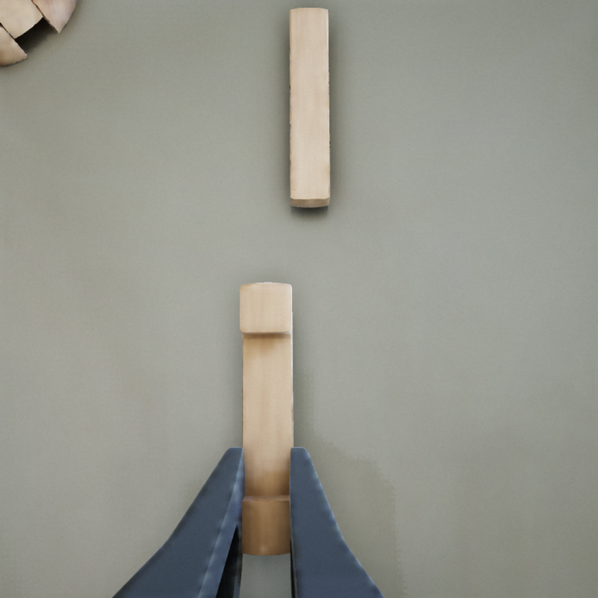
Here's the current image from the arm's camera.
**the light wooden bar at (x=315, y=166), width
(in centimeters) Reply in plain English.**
The light wooden bar at (x=315, y=166) has a width of 1.1 cm.

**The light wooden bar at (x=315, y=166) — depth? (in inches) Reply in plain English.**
Along the camera's viewing axis, the light wooden bar at (x=315, y=166) is 6.3 in out.

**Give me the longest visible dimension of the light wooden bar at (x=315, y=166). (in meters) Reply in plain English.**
Measured along its longest side, the light wooden bar at (x=315, y=166) is about 0.059 m.

